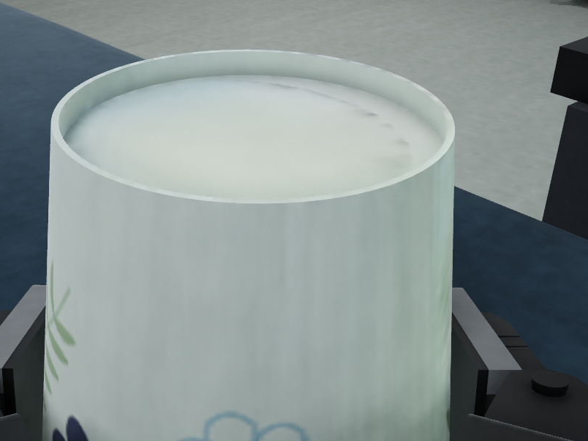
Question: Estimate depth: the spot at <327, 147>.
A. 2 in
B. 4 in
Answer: B. 4 in

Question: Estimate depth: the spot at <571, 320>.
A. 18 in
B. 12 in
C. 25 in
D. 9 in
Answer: D. 9 in

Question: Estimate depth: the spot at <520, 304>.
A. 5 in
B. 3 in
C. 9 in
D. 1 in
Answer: C. 9 in

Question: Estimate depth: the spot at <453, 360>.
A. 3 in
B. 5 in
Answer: B. 5 in

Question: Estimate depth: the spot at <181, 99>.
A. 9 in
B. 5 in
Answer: B. 5 in

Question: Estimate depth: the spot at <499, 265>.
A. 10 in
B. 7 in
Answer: A. 10 in

